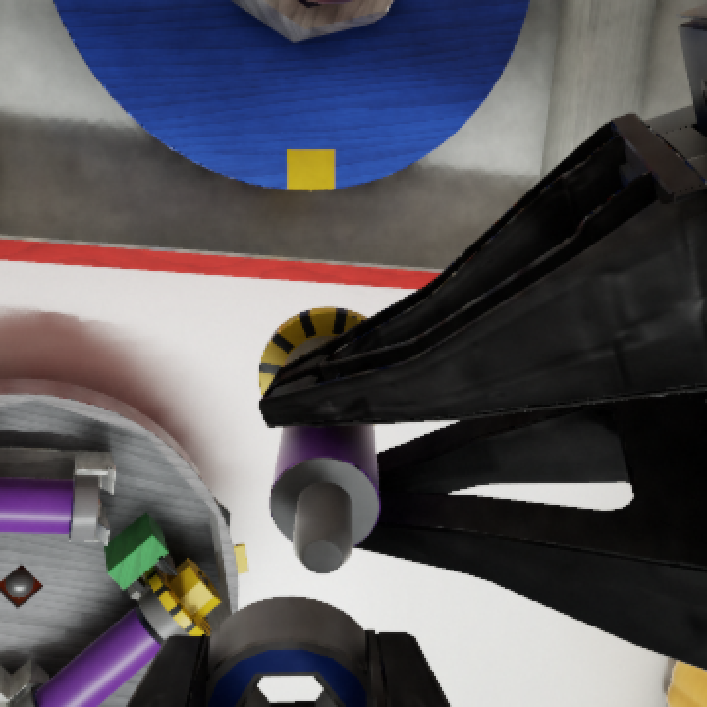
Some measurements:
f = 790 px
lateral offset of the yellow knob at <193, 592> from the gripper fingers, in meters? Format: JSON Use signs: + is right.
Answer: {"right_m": -0.036}
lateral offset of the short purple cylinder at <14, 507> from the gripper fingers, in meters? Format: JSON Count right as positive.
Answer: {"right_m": -0.091}
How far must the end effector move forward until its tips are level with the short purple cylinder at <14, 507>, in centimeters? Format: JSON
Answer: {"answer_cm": 12.5}
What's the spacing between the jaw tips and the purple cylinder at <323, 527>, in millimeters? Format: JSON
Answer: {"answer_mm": 23}
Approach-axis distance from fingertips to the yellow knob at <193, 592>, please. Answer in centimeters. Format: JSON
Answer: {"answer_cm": 12.7}
